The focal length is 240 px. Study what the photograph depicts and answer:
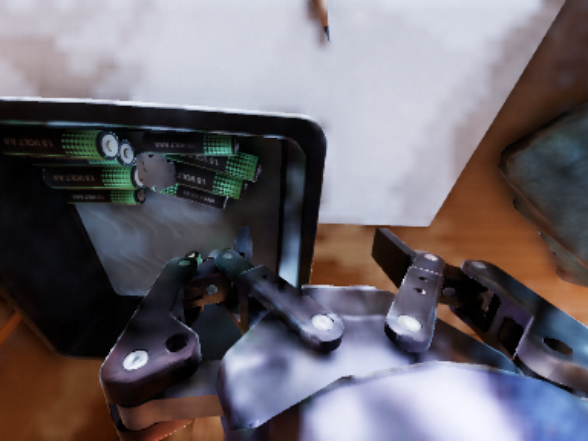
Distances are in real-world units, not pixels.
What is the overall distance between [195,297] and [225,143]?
0.074 metres

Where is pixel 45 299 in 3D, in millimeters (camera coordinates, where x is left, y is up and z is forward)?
(161, -51, 137)

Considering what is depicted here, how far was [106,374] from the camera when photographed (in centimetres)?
5.3

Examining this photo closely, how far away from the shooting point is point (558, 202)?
0.452 feet

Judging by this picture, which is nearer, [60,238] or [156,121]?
[156,121]

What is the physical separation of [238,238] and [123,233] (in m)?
0.094

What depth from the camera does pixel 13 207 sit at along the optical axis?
11.4cm

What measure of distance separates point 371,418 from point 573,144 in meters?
0.154

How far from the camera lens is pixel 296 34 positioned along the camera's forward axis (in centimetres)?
10.2

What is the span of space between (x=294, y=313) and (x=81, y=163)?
13.7 cm

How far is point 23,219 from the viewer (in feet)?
0.393

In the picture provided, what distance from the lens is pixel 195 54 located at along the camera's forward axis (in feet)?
0.342

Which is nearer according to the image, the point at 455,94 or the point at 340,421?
the point at 340,421

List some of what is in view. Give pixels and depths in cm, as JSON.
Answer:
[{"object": "battery", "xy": [111, 181], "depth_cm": 12.3}]

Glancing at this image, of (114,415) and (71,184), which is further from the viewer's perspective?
(71,184)

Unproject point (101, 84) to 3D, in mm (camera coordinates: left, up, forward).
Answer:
(97, 68, 110)

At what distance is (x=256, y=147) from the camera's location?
133 millimetres

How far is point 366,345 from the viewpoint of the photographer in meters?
0.070
